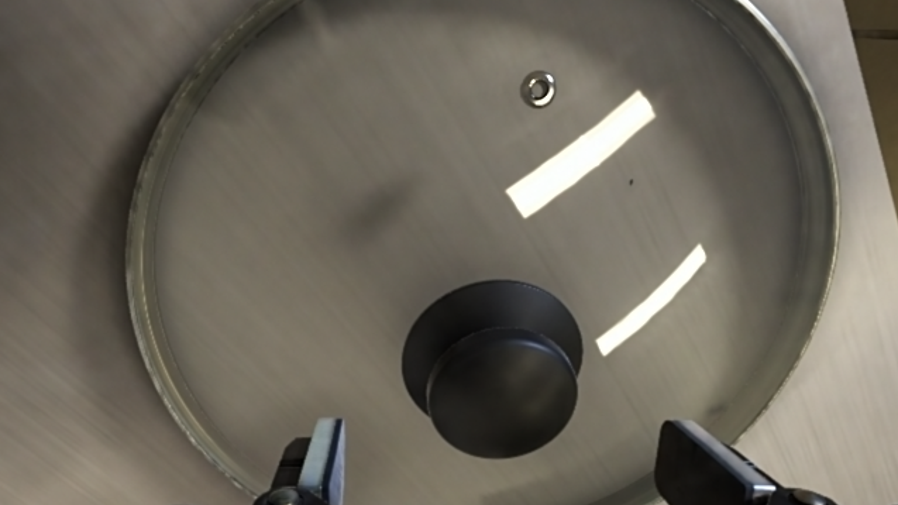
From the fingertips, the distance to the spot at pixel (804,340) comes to 134 mm.
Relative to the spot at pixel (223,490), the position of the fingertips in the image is higher.
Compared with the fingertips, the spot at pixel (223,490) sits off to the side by 107 mm to the left.
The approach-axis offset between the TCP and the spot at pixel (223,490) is 81 mm.
